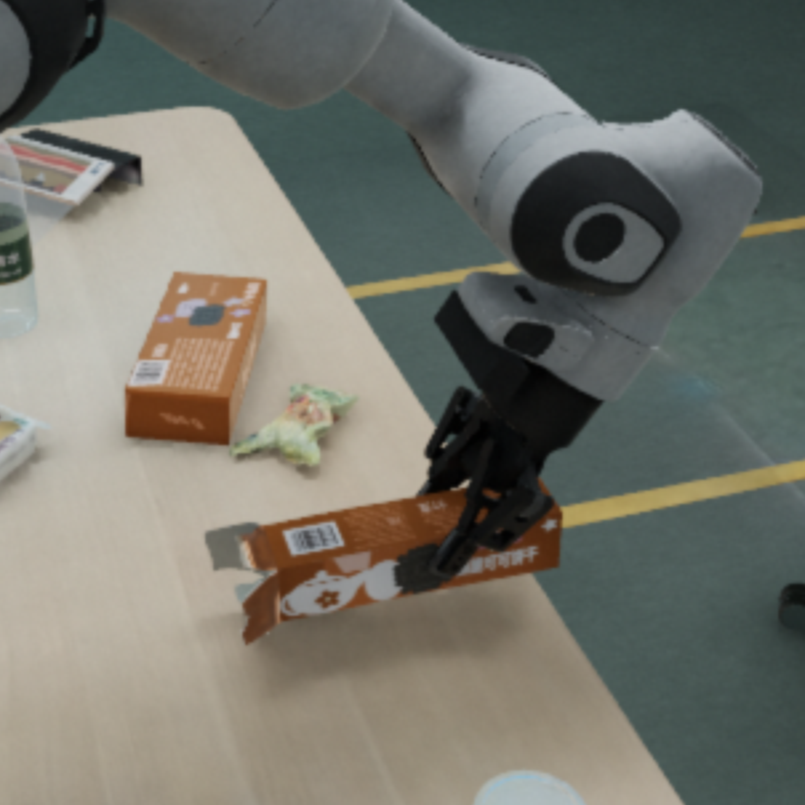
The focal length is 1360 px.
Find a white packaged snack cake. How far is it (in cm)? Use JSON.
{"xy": [9, 441], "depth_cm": 114.3}
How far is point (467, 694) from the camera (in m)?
0.952
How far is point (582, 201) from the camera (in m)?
0.780
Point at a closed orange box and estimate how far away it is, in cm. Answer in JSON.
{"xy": [198, 363], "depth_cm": 120.4}
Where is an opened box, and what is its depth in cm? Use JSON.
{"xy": [305, 585], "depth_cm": 94.5}
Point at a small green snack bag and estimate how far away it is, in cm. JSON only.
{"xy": [294, 441], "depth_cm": 117.0}
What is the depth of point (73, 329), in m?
1.350
